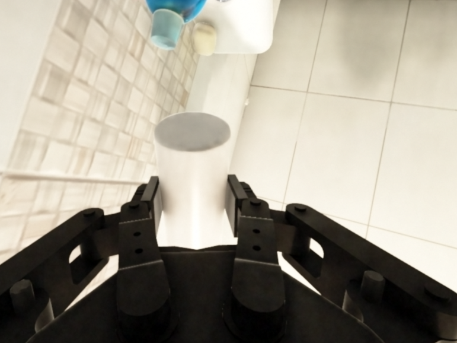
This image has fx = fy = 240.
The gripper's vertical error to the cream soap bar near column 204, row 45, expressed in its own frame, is 0.14m up.
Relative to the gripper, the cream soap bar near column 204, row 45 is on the right.
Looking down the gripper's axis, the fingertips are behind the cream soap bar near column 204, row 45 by 0.38m.
